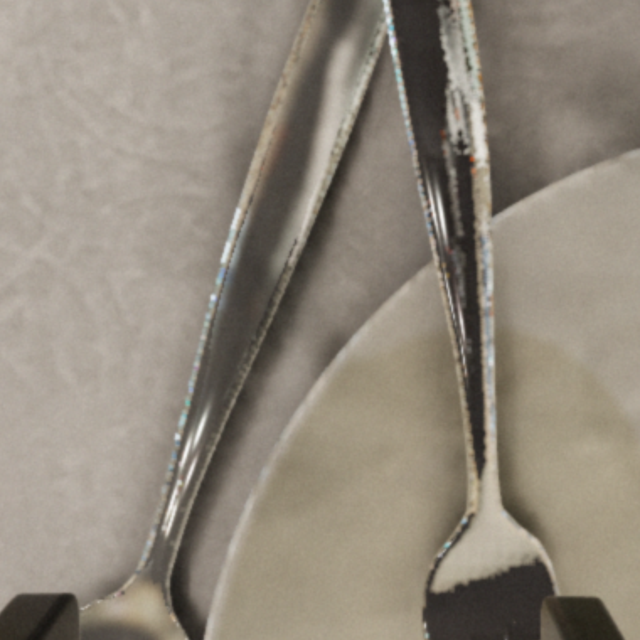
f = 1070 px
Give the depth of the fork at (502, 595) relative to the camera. Approximately 19.7cm.
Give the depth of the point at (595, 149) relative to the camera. Approximately 21.3cm.
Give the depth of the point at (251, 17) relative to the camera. Approximately 21.8cm.
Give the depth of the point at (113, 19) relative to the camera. Approximately 21.9cm.
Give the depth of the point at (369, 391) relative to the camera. Approximately 18.6cm.
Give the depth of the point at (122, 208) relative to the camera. Approximately 21.7cm.
